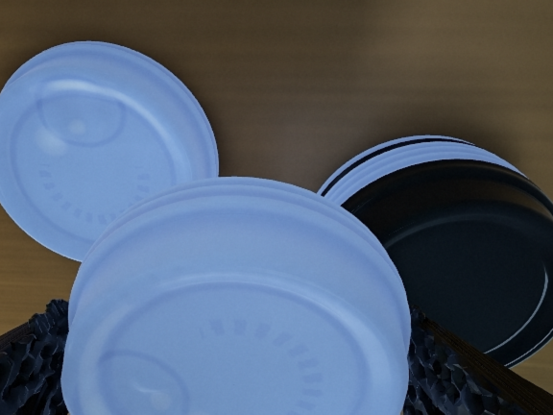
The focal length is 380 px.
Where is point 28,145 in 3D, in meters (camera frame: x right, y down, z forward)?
(-0.082, -0.020, 0.116)

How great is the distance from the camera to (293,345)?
76 mm

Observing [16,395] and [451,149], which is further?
[451,149]

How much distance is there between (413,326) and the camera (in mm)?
87

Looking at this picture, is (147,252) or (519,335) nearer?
(147,252)

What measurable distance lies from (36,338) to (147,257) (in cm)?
3.4

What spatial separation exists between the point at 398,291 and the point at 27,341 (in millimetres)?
75

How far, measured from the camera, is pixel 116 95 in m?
0.108

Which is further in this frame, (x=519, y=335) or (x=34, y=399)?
(x=519, y=335)

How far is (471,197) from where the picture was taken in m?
0.103

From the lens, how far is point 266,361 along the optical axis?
0.255ft

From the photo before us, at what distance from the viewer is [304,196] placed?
0.260ft

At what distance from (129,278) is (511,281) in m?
0.110

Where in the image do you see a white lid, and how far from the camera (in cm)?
(435, 155), 11.8 cm

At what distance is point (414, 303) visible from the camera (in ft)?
0.396

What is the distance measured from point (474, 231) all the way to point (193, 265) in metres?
0.084

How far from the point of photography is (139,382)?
0.254ft

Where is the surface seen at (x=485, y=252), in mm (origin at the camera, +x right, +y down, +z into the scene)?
(59, 13, 113)
